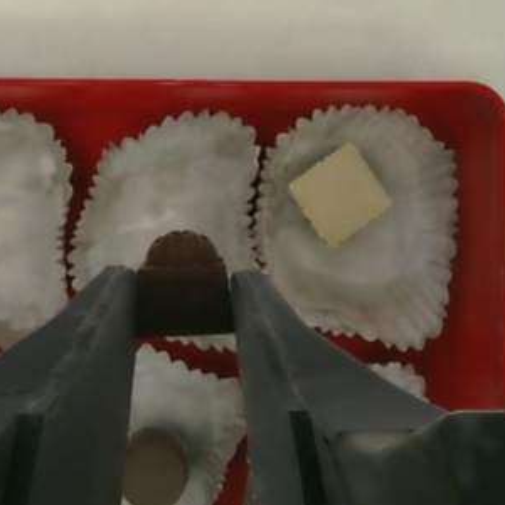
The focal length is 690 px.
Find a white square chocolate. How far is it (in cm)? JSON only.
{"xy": [342, 179], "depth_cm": 24.1}
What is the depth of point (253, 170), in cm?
23.3
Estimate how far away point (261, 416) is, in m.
0.107
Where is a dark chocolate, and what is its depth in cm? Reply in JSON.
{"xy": [170, 280], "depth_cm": 14.2}
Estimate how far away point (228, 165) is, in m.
0.248
